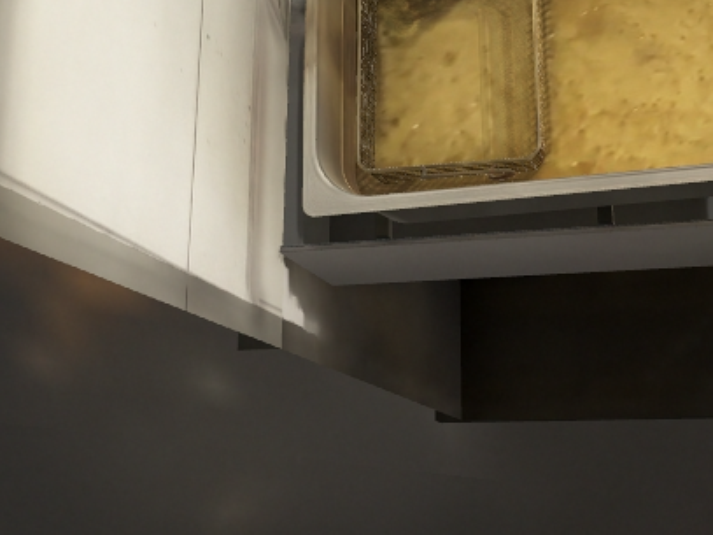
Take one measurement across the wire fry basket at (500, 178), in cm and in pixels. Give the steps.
Physical size ≈ 18.2 cm
Edge pixels: (357, 43), (542, 43)
Size in the image = 542 - 357 = 185 px
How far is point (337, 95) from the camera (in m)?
1.034
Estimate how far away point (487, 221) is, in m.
1.168
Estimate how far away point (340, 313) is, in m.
1.319
